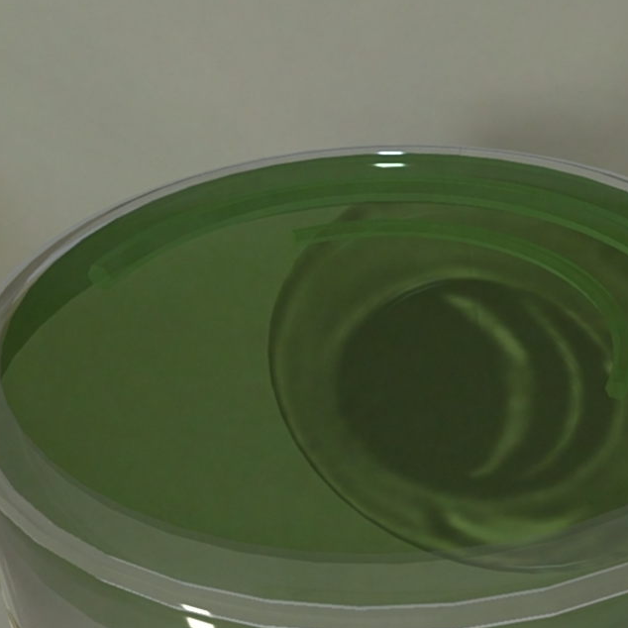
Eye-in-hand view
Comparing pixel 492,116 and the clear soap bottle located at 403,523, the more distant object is pixel 492,116.
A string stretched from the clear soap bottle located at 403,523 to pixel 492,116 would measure 66 millimetres.
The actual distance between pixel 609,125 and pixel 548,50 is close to 11 millimetres.
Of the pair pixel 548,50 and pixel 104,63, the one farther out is pixel 104,63.
